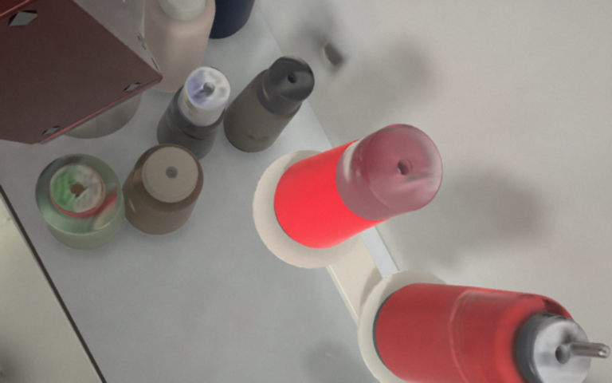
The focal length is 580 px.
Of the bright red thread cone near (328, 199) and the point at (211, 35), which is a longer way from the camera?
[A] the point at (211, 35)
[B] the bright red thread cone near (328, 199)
A
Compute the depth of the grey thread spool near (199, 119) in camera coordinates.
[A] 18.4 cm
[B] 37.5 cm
B
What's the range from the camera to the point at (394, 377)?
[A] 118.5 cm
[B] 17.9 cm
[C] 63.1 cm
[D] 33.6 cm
D
